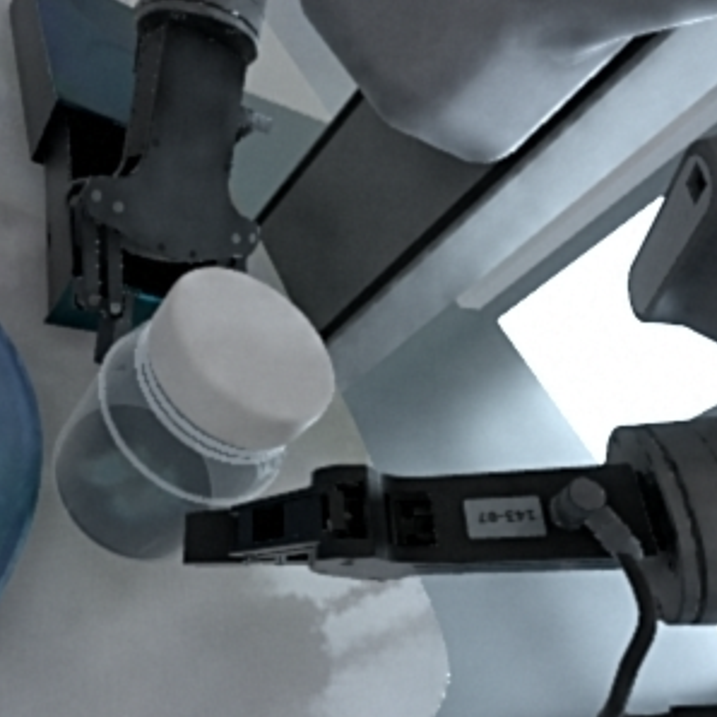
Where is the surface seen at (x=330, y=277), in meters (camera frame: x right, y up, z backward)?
(-0.045, 0.103, -0.684)

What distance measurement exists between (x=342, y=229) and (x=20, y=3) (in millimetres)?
394

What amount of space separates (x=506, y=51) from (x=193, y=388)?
356 mm

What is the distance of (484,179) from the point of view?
22.34 inches

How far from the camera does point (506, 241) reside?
0.677m

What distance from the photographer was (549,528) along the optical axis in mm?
173

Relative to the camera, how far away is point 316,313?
0.699 meters

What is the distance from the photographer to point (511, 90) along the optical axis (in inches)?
17.56

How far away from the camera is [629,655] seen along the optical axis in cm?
14.0

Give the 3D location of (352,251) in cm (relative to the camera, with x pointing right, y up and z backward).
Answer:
(-1.9, 13.0, -66.4)

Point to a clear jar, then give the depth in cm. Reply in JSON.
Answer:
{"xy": [104, 458], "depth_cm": 19.1}

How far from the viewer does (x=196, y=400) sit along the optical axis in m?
0.173

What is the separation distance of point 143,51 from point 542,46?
298 millimetres

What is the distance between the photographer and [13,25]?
463mm
